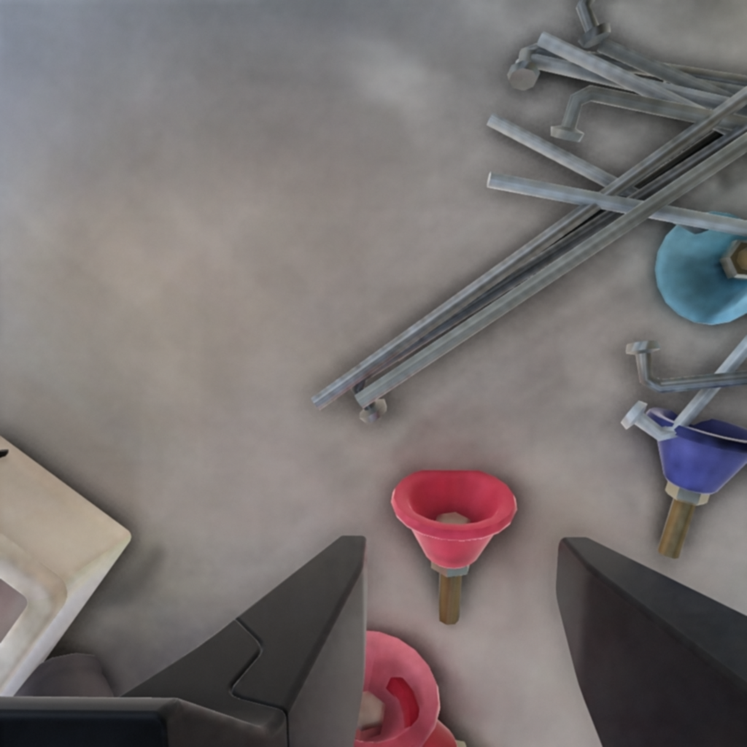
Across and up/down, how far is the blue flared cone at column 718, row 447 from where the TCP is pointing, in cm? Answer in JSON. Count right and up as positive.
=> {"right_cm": 4.5, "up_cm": 1.5}
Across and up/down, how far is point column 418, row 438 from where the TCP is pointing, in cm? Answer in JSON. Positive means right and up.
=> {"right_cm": -0.5, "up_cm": 1.1}
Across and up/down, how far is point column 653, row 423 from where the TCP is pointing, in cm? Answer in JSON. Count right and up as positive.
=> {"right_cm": 3.6, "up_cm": 1.8}
